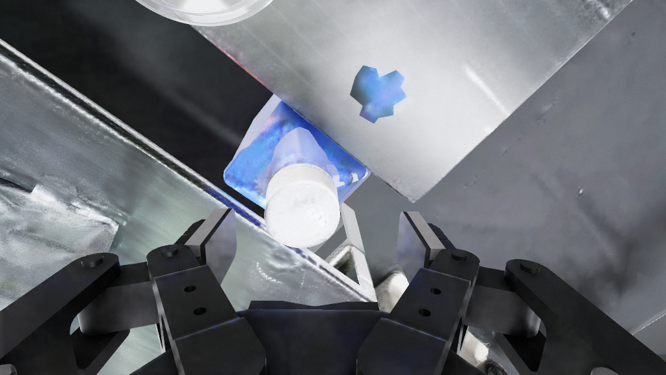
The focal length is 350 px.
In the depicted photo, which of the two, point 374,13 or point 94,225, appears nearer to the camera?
point 374,13

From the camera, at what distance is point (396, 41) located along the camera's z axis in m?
0.18

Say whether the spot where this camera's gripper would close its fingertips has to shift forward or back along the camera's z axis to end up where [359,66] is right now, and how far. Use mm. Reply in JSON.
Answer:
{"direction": "forward", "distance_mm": 33}

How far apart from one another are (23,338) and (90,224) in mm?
165

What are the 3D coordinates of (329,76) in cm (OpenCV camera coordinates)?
(-0.2, -5.9, 18.4)

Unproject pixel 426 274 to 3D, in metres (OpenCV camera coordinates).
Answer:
(0.023, 0.021, 0.086)

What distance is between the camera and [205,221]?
12.8cm

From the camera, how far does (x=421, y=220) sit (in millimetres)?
136

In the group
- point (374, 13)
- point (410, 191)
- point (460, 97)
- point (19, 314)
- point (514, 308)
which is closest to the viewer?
point (19, 314)

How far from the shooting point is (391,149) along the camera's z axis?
0.20m

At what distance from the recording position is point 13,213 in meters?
0.18

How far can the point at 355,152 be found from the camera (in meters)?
0.20

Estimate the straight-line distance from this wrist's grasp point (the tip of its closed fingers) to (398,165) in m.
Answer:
0.08

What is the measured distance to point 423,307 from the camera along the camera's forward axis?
73 mm

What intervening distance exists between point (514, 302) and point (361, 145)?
12.3cm

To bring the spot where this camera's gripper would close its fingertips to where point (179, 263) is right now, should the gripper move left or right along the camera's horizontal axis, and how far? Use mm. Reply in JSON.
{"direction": "left", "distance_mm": 36}

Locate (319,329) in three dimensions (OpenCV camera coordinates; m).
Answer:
(-0.003, 0.030, 0.074)

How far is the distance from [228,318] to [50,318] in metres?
0.04

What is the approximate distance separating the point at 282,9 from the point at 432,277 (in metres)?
0.14

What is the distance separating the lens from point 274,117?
0.673 ft

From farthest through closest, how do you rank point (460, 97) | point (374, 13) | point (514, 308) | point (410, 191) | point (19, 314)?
point (410, 191)
point (460, 97)
point (374, 13)
point (514, 308)
point (19, 314)

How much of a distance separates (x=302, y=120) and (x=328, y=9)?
0.06 meters

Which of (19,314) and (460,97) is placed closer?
(19,314)

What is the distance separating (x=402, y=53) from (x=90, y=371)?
178 millimetres

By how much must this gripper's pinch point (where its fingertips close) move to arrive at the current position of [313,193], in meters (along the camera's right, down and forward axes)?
(-0.003, -0.015, 0.023)

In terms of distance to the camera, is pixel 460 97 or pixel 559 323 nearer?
pixel 559 323

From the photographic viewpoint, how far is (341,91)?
0.19m
